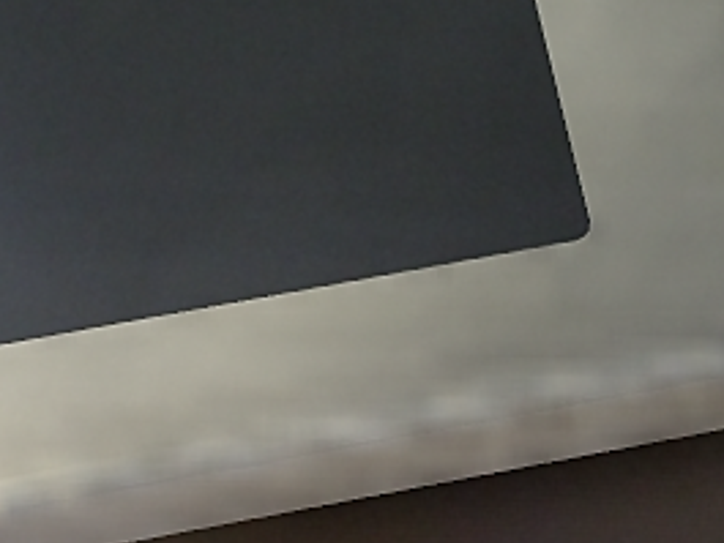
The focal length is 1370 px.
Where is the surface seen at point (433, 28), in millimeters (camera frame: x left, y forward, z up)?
(-4, 86, 15)

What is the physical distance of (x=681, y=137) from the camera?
8.3 cm

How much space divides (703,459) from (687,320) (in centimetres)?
2.2

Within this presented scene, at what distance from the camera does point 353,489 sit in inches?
3.47

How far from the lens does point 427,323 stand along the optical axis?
0.079 meters

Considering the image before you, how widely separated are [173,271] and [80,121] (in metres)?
0.011

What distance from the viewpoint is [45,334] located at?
0.262 ft

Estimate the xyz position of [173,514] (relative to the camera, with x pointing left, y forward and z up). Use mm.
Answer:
(12, 86, -15)

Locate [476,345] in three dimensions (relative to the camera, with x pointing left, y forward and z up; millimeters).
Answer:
(-7, 79, -4)

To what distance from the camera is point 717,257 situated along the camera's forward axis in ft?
0.263

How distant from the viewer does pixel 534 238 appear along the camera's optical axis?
8.1 cm

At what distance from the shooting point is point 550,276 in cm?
8.0

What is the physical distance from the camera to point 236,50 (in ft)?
0.284

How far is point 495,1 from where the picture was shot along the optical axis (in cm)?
8.7

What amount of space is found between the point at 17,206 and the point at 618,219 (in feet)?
0.116
